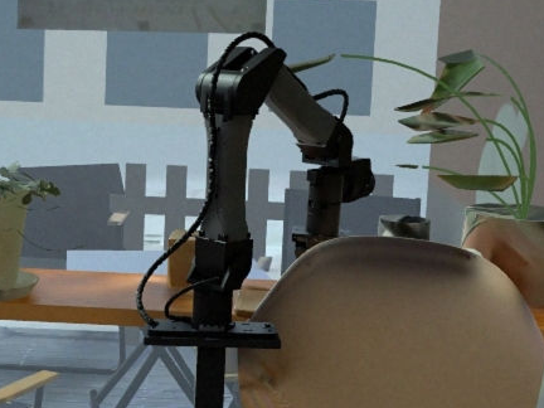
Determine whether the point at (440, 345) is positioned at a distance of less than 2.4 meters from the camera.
Yes.

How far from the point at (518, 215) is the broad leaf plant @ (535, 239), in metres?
Approximately 0.15 meters.

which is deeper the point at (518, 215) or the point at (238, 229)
The point at (518, 215) is farther.

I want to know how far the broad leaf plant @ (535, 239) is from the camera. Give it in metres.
Looks like 2.06 meters.

